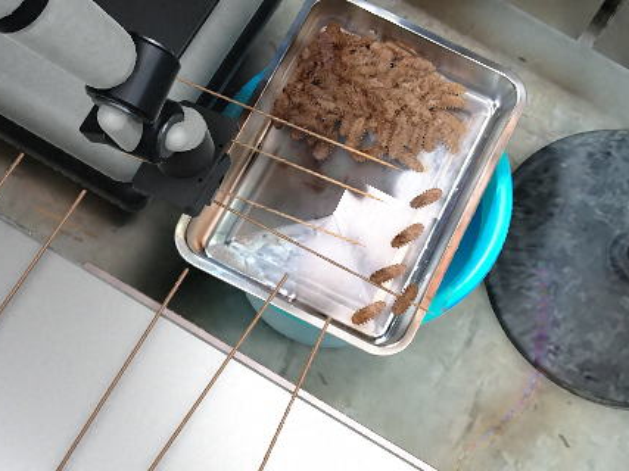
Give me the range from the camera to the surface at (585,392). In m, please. 1.71 meters
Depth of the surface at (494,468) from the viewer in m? 1.69 meters
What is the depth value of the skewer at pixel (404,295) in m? 1.21 meters
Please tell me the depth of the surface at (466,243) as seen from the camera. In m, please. 1.54 meters
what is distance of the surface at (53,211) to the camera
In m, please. 1.74 meters
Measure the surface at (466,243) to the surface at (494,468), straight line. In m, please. 0.35 meters
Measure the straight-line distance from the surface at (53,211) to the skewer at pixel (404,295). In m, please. 0.71 meters
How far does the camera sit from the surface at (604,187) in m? 1.79 meters
